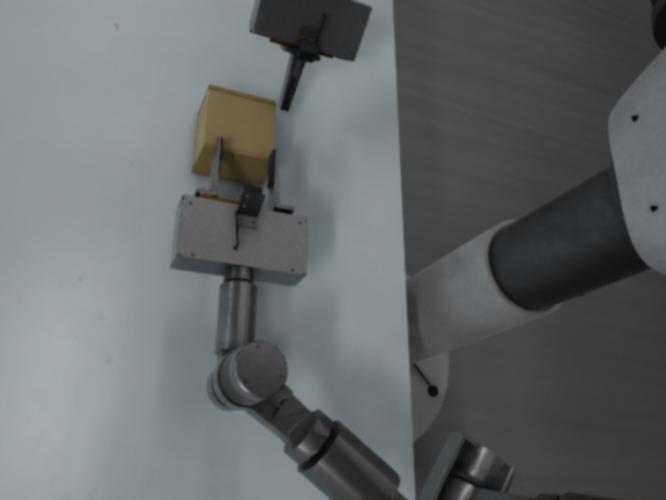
[request] What's the range from the camera to the surface at (544, 114) (meters)?
[reply] From the viewpoint of this photo, the surface at (544, 114) is 2.50 m away.
[request] Compute the depth of the surface at (319, 331) in camera coordinates. Measure in meters.
[reply] The surface at (319, 331) has a depth from the camera of 0.90 m.
[request] Who is nearer to the camera, the surface at (408, 314) or the surface at (627, 214)?
[reply] Of the surface at (408, 314) and the surface at (627, 214), the one in front from the camera's view is the surface at (627, 214).
